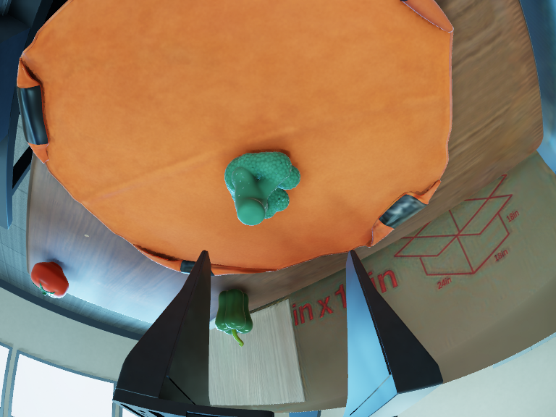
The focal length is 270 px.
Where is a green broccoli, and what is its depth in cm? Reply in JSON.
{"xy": [262, 197], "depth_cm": 16.1}
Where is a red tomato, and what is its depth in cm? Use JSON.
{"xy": [52, 277], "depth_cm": 25.3}
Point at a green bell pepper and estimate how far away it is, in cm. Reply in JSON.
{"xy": [234, 306], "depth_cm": 31.8}
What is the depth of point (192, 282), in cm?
11.9
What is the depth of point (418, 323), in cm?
23.8
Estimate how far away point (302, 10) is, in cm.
11.3
